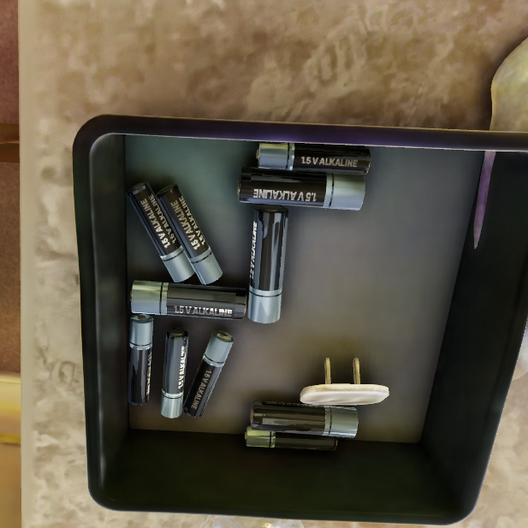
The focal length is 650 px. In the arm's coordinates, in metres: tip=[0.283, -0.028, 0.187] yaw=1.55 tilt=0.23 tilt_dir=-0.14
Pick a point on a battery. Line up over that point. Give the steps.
Battery: at (267, 190)
Where the gripper would land: (230, 198)
Gap right in the image ≈ 0.015 m
Gap up in the image ≈ 0.007 m
Image right, in the arm's axes = (cos(yaw), sin(yaw)) = (cos(1.55), sin(1.55)) = (0.021, 1.000)
Image up, in the arm's axes = (-sin(yaw), cos(yaw)) = (-1.000, 0.021)
Move = gap right · image right + gap up · image up = 0.015 · (0.021, 1.000) + 0.007 · (-1.000, 0.021) = (-0.007, 0.015) m
Target = tip + move = (0.283, -0.028) + (-0.007, 0.015) = (0.276, -0.013) m
Length of the move = √((-0.007)² + 0.015²) = 0.017 m
Already lined up (within 0.02 m)? 0.017 < 0.02, so yes
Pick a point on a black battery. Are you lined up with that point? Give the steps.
Black battery: at (275, 217)
Where the gripper would land: (230, 198)
Gap right in the image ≈ 0.018 m
Gap up in the image ≈ -0.004 m
Image right, in the arm's axes = (cos(yaw), sin(yaw)) = (cos(1.55), sin(1.55)) = (0.021, 1.000)
Image up, in the arm's axes = (-sin(yaw), cos(yaw)) = (-1.000, 0.021)
Move = gap right · image right + gap up · image up = 0.018 · (0.021, 1.000) + (-0.004) · (-1.000, 0.021) = (0.004, 0.018) m
Target = tip + move = (0.283, -0.028) + (0.004, 0.018) = (0.287, -0.010) m
Length of the move = √(0.004² + 0.018²) = 0.018 m
Lined up (within 0.02 m)? 0.018 < 0.02, so yes
